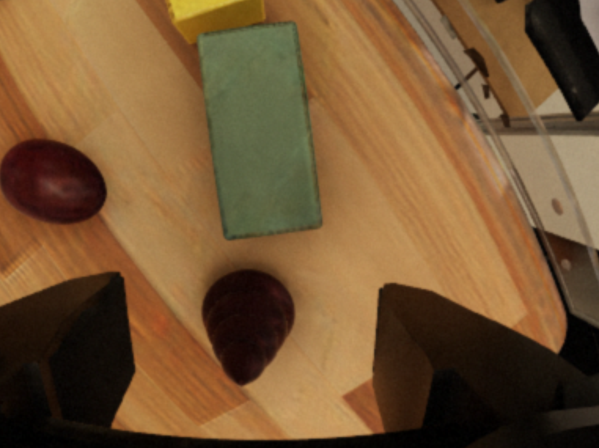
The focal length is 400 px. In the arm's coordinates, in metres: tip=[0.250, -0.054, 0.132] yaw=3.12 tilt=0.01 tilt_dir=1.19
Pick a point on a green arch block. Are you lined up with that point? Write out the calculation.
Green arch block: pixel (255, 107)
Going straight down, the gripper lands at: (258, 243)
Gap right in the image ≈ 0.000 m
Gap up in the image ≈ 0.046 m
Image right, in the arm's axes = (cos(yaw), sin(yaw)) = (cos(3.12), sin(3.12)) = (-1.000, 0.022)
Image up, in the arm's axes = (-sin(yaw), cos(yaw)) = (-0.022, -1.000)
Move = gap right × image right + gap up × image up = 0.000 × (-1.000, 0.022) + 0.046 × (-0.022, -1.000) = (-0.001, -0.046) m
Target = tip + move = (0.250, -0.054) + (-0.001, -0.046) = (0.249, -0.100) m
Distance to move = √((-0.001)² + (-0.046)²) = 0.046 m
Lined up (within 0.02 m)? 0.046 ≥ 0.02, so no
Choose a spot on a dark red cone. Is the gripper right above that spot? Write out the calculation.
Dark red cone: pixel (230, 318)
Going straight down, the gripper lands at: (258, 243)
Gap right in the image ≈ -0.008 m
Gap up in the image ≈ -0.015 m
Image right, in the arm's axes = (cos(yaw), sin(yaw)) = (cos(3.12), sin(3.12)) = (-1.000, 0.022)
Image up, in the arm's axes = (-sin(yaw), cos(yaw)) = (-0.022, -1.000)
Move = gap right × image right + gap up × image up = -0.008 × (-1.000, 0.022) + (-0.015) × (-0.022, -1.000) = (0.008, 0.015) m
Target = tip + move = (0.250, -0.054) + (0.008, 0.015) = (0.258, -0.039) m
Distance to move = √(0.008² + 0.015²) = 0.017 m
Lined up (within 0.02 m)? 0.017 < 0.02, so yes
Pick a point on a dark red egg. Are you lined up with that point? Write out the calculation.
Dark red egg: pixel (49, 190)
Going straight down, the gripper lands at: (258, 243)
Gap right in the image ≈ -0.073 m
Gap up in the image ≈ 0.020 m
Image right, in the arm's axes = (cos(yaw), sin(yaw)) = (cos(3.12), sin(3.12)) = (-1.000, 0.022)
Image up, in the arm's axes = (-sin(yaw), cos(yaw)) = (-0.022, -1.000)
Move = gap right × image right + gap up × image up = -0.073 × (-1.000, 0.022) + 0.020 × (-0.022, -1.000) = (0.073, -0.022) m
Target = tip + move = (0.250, -0.054) + (0.073, -0.022) = (0.323, -0.076) m
Distance to move = √(0.073² + (-0.022)²) = 0.076 m
Lined up (within 0.02 m)? 0.076 ≥ 0.02, so no
